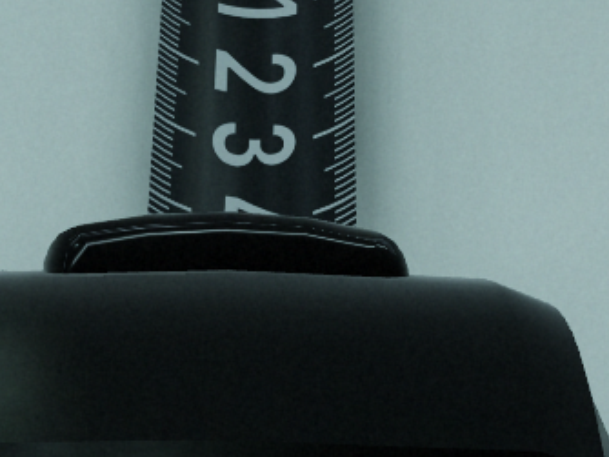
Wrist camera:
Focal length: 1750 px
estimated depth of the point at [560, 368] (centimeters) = 9.0
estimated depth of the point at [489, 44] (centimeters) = 20.8
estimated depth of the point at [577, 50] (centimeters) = 20.8
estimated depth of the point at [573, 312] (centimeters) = 18.7
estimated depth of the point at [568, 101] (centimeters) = 20.3
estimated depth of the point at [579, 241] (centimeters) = 19.2
